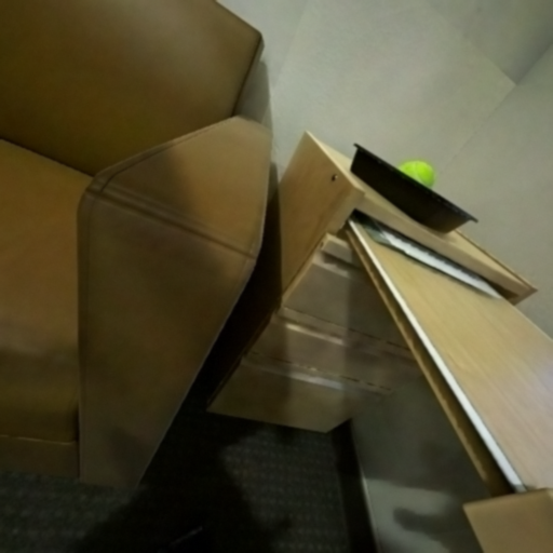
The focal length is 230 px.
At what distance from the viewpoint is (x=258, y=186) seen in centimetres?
23.3

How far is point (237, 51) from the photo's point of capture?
1.664 ft

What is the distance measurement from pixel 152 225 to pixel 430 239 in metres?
0.354

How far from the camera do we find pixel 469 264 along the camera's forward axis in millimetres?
362

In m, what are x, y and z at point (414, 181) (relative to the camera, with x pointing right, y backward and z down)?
(0.187, -0.317, -0.128)

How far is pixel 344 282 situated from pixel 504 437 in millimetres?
244

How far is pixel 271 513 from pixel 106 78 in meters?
1.093

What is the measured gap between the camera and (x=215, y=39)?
19.37 inches

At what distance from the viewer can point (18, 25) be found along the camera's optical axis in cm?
44.4

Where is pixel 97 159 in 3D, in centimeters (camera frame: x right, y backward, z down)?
(-43.5, -56.8, -28.5)

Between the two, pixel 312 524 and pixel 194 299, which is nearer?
pixel 194 299

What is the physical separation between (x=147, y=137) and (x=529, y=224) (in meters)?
0.891

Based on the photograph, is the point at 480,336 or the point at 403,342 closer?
the point at 480,336

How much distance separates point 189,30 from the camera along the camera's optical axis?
1.570 ft

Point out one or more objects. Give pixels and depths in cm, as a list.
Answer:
- drawer (334, 394): 57.8 cm
- black dish (432, 210): 31.8 cm

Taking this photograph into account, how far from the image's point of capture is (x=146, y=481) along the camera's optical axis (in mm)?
546

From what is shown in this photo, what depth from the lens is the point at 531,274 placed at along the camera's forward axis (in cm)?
48.5

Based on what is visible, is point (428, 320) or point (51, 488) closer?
point (428, 320)
